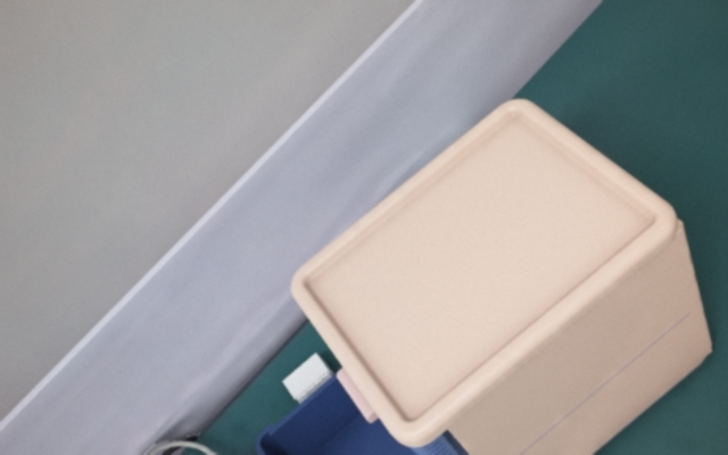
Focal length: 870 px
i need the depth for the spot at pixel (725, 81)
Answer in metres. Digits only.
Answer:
0.640
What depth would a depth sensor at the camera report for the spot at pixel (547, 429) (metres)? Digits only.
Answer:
0.477
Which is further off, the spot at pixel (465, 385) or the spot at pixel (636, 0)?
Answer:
spot at pixel (636, 0)
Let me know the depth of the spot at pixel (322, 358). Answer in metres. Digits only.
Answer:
0.648
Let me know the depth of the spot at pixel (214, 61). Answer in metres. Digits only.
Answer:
0.534
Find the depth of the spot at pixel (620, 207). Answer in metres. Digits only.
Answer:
0.443
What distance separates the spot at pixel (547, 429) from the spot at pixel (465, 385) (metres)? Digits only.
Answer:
0.086
